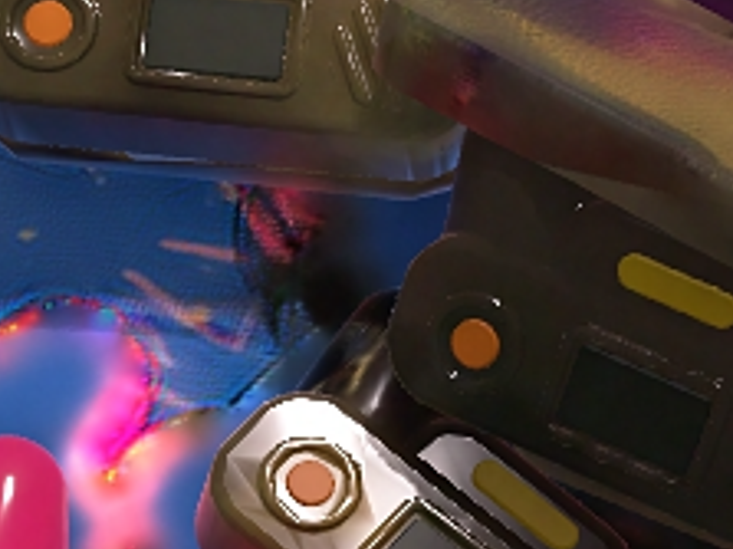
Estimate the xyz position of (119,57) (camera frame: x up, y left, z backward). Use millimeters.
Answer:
(45, 51, -954)

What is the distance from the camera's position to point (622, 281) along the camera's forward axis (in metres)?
0.906

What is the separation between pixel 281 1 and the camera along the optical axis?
95.6cm

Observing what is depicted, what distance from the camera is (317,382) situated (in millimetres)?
950

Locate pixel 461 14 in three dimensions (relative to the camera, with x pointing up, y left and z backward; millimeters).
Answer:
(51, -19, -917)

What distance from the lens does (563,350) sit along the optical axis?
2.988 feet

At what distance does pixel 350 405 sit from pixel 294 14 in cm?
8.2

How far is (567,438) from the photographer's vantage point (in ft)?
2.997

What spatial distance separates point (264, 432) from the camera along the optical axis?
36.87 inches

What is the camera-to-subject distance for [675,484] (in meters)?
0.906

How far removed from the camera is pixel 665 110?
0.900 m

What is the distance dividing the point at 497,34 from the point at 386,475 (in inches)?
3.67
